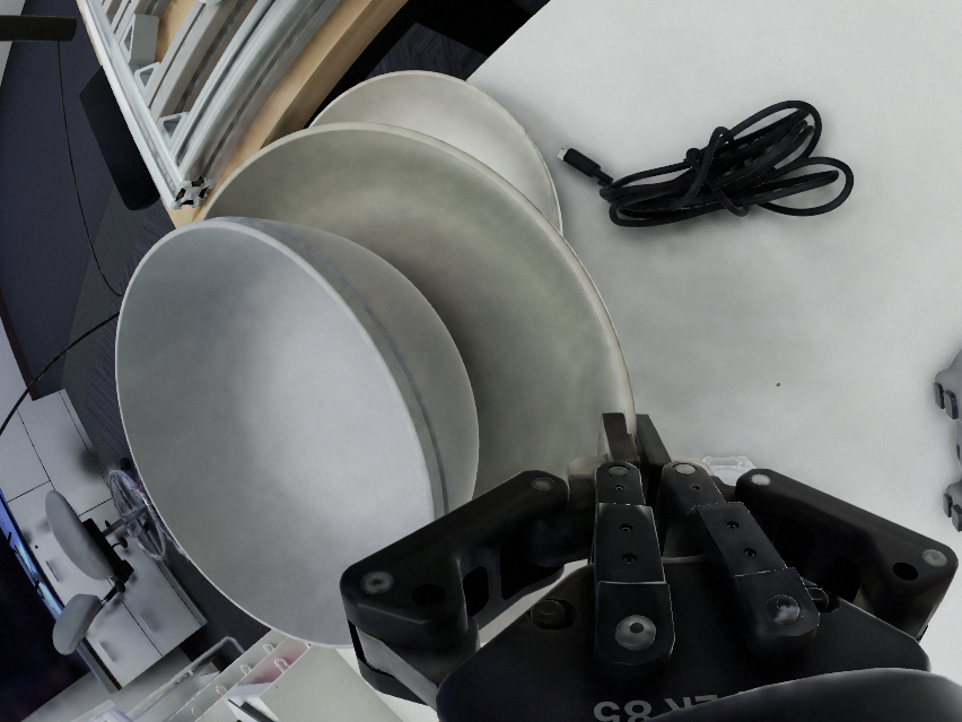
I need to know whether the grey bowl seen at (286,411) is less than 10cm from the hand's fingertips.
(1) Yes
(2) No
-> (2)
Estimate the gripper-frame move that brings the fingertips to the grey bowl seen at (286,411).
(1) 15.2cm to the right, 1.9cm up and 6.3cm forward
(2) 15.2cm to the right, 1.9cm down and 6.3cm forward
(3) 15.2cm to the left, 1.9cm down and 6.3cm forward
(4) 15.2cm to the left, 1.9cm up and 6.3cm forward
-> (3)
